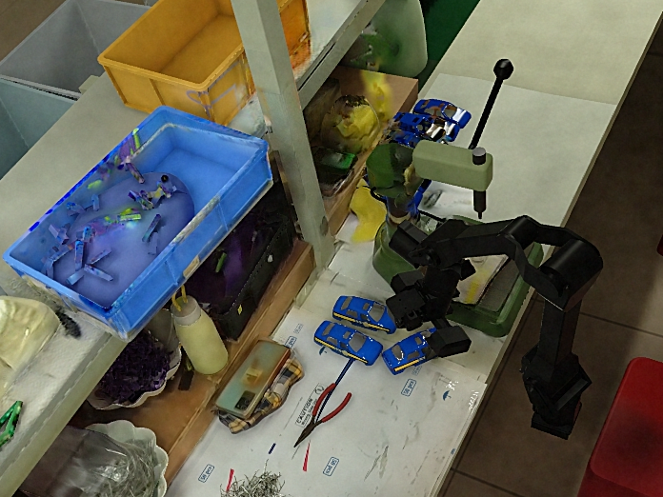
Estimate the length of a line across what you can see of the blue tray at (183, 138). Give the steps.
Real size ≈ 38.2 cm
Opposite edges: (60, 305), (223, 125)
Size in pixels = √((223 − 60)² + (305 − 125)²) = 243 px
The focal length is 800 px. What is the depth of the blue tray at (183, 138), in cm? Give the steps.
Depth = focal length × real size / size in pixels = 800 × 38.2 / 243 = 125.8 cm
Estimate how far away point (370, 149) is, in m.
1.734
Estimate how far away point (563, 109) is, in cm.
177.5
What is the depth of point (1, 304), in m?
1.149
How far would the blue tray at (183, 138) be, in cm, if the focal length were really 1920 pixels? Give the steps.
Depth = focal length × real size / size in pixels = 1920 × 38.2 / 243 = 301.8 cm
